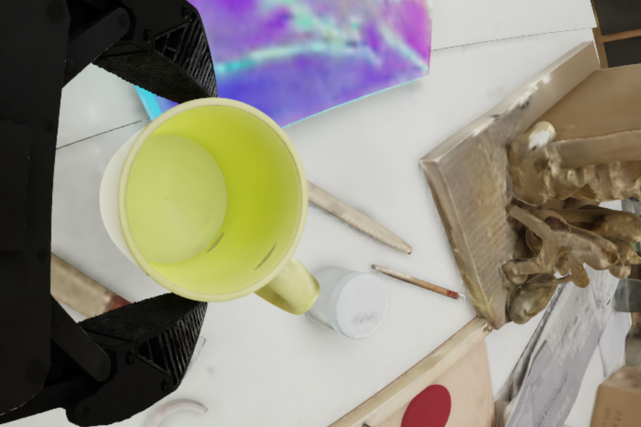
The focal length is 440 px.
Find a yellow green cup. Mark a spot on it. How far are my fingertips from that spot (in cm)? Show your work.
Where the fingertips would meet: pixel (213, 200), depth ≈ 19.8 cm
Yellow green cup: pixel (213, 170), depth ≈ 25.1 cm
Forward = object depth − fingertip depth = 25.1 − 19.8 = 5.3 cm
Right of the fingertips ≈ -1.8 cm
Down from the fingertips ≈ -1.6 cm
Total distance = √(forward² + right² + down²) = √(5.3² + (-1.8)² + (-1.6)²) = 5.8 cm
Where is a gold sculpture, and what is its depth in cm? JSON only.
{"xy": [518, 191], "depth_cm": 53.4}
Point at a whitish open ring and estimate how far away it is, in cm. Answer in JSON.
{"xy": [156, 416], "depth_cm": 30.0}
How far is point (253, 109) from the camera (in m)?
0.168
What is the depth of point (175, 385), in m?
0.140
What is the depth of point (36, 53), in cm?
6.1
